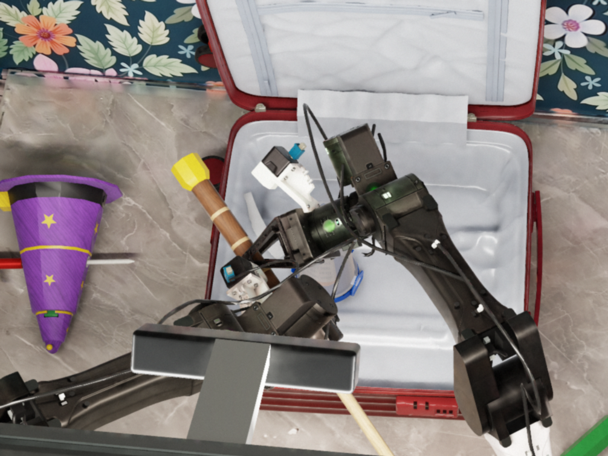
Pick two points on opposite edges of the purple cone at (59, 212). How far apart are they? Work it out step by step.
Actual size ≈ 9.4 cm
Edges: (58, 245), (61, 174)
Size in pixels = √((61 − 58)² + (245 − 174)²) = 71 px
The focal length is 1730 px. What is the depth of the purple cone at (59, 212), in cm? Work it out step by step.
Distance from the camera = focal length × actual size / size in pixels = 1730 × 9.4 / 71 = 229.0 cm
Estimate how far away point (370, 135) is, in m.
2.01
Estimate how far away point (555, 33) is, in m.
2.36
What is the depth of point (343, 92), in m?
2.33
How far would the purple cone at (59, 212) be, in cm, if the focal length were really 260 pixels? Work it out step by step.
Distance from the camera = focal length × actual size / size in pixels = 260 × 9.4 / 71 = 34.4 cm
